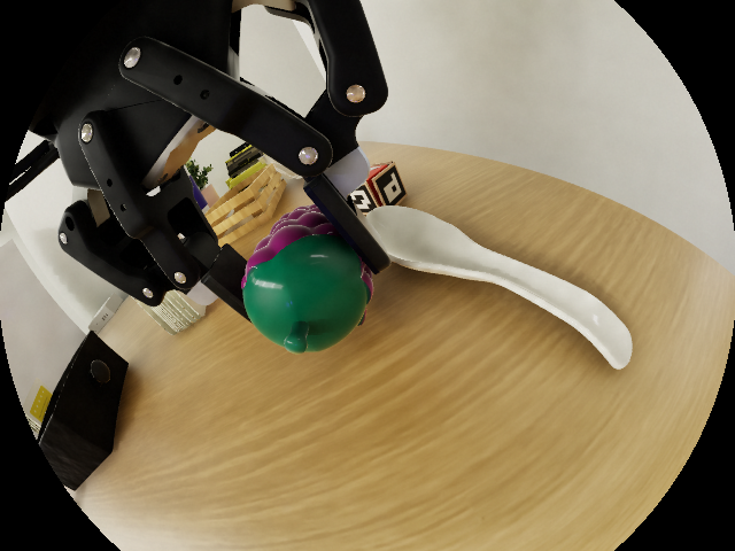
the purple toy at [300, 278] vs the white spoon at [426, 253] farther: The white spoon
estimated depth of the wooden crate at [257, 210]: 292 mm
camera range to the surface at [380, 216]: 141 mm
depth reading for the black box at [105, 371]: 137 mm
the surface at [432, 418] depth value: 71 mm
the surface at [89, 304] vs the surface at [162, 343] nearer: The surface at [162, 343]
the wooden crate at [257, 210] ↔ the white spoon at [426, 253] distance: 245 mm
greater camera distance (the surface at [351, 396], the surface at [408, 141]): The surface at [408, 141]
